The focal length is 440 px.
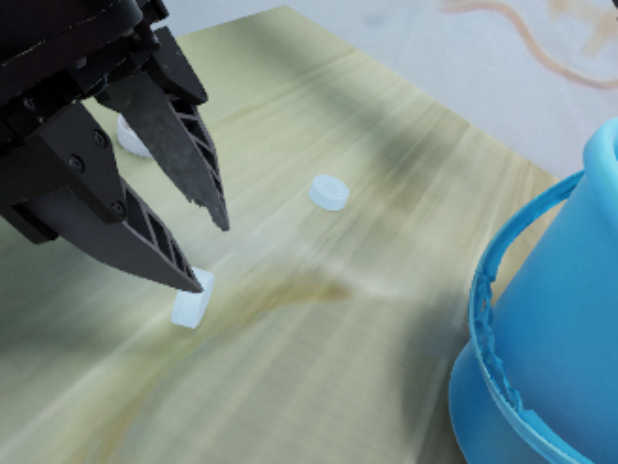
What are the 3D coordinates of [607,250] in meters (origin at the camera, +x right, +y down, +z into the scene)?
(0.118, 0.009, 0.154)

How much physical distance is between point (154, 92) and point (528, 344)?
0.203m

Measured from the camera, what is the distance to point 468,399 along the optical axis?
9.25 inches

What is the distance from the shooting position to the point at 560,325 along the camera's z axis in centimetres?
17.2

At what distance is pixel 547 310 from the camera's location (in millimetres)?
182

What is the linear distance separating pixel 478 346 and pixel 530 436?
5.3 centimetres

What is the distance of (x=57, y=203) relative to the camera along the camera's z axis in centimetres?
16.4

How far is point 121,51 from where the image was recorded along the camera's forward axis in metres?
0.188

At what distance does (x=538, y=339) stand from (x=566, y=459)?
2.20 inches

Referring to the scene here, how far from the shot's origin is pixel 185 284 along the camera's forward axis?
0.206 metres

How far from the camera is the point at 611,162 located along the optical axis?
16.1 centimetres

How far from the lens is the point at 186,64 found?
0.743 feet

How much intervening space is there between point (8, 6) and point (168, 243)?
8.2cm

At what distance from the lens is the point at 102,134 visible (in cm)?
16.6

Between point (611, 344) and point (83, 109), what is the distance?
0.202 metres

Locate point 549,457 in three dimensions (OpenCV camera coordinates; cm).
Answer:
(10.2, 9.6, 15.7)

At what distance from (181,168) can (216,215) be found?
0.093 feet

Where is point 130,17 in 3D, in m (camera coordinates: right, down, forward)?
(-0.054, -0.066, 0.171)
